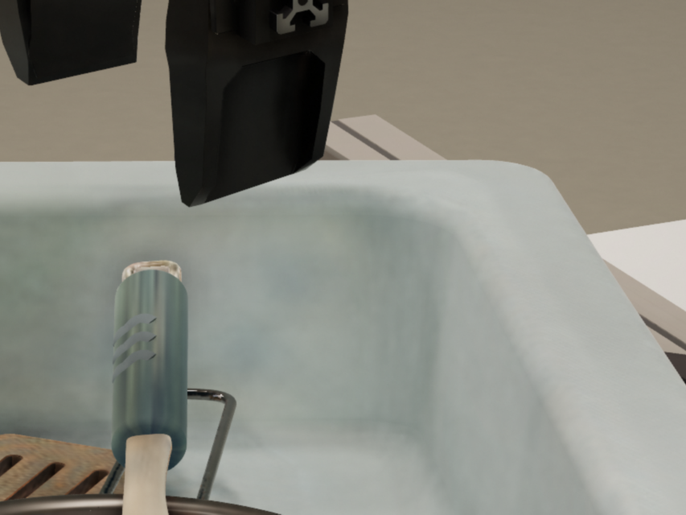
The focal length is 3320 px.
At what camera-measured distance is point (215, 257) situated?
71.0 centimetres

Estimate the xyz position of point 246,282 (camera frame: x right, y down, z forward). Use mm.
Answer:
(-21, 5, 713)

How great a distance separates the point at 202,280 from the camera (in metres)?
0.71

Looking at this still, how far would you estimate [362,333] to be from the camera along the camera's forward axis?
719 millimetres

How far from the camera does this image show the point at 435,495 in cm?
68.6

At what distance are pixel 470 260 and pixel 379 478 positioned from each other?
5.7 centimetres

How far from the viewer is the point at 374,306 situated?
2.352 feet

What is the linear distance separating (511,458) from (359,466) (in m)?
0.10

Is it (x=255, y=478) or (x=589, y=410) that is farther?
(x=255, y=478)

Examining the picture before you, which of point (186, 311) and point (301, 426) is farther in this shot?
point (301, 426)

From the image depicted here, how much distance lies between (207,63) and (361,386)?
18.3cm

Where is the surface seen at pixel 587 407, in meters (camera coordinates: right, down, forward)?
(0.043, 0.027, 0.587)

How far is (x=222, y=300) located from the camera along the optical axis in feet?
2.34

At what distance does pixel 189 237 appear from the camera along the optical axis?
27.89 inches

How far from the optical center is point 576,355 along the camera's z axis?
0.61m

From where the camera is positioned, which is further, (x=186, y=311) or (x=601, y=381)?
(x=186, y=311)

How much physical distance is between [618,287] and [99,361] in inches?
4.89

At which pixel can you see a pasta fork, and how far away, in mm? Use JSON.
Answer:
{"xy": [154, 363], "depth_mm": 643}
